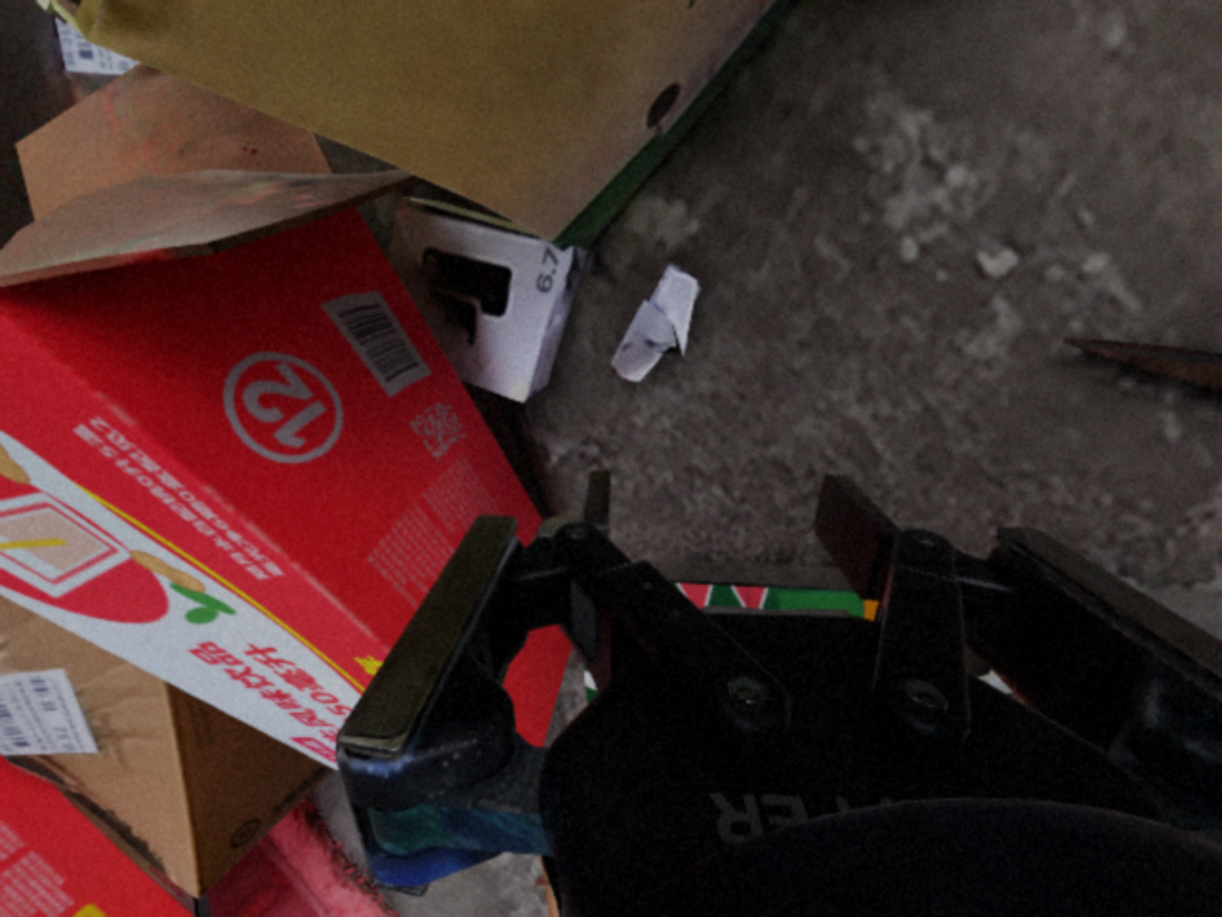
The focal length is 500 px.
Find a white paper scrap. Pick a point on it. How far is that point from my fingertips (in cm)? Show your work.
Where the fingertips would meet: pixel (711, 488), depth ≈ 17.1 cm
White paper scrap: pixel (678, 295), depth ≈ 29.7 cm
Forward = object depth - fingertip depth = 29.7 - 17.1 = 12.6 cm
Right of the fingertips ≈ 0.6 cm
Down from the fingertips ≈ -10.8 cm
Total distance = sqrt(forward^2 + right^2 + down^2) = sqrt(12.6^2 + 0.6^2 + (-10.8)^2) = 16.6 cm
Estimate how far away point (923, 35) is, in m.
0.28
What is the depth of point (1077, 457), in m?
0.29
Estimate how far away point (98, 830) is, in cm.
37.9
